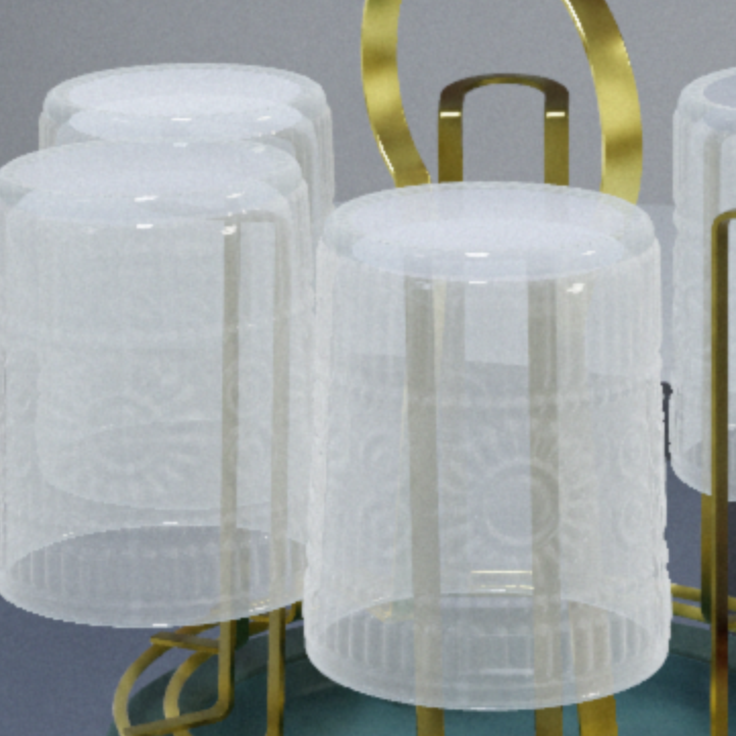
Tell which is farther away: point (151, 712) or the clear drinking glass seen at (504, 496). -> point (151, 712)
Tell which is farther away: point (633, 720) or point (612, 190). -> point (633, 720)
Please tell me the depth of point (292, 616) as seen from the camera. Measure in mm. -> 965
